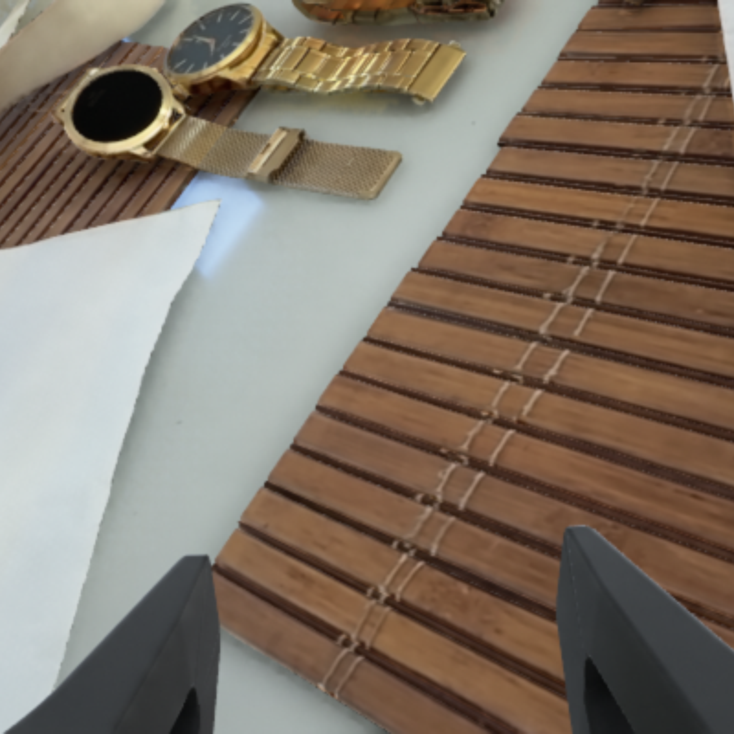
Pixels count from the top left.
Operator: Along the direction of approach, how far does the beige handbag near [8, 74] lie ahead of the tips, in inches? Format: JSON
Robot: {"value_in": 15.0}
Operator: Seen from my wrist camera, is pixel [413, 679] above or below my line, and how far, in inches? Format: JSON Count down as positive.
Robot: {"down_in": 3.1}
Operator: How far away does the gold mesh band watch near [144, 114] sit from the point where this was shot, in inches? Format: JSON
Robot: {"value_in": 14.6}
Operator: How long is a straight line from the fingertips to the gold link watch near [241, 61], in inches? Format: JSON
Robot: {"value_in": 11.7}
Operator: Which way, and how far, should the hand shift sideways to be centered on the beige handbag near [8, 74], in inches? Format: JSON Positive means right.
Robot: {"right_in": -6.7}
